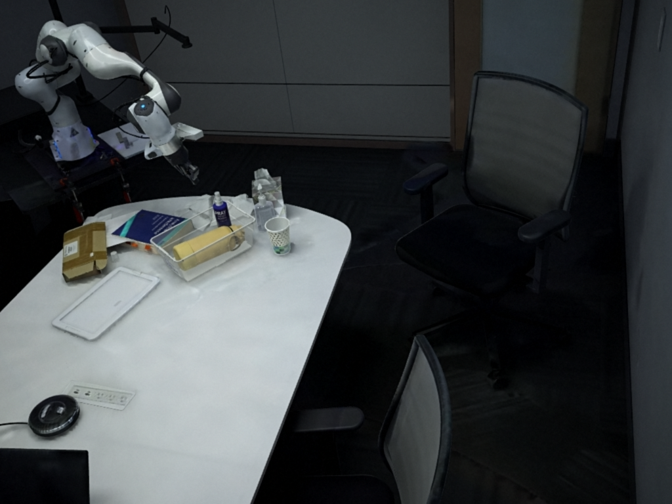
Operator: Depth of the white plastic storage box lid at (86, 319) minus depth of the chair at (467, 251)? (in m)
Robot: -0.39 meters
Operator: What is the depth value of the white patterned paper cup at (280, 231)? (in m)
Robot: 2.50 meters
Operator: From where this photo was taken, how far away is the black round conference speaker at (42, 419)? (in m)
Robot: 2.02 meters
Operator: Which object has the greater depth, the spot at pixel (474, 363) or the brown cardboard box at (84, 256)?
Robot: the spot at pixel (474, 363)
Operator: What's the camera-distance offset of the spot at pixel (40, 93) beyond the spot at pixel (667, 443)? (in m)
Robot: 0.83 meters
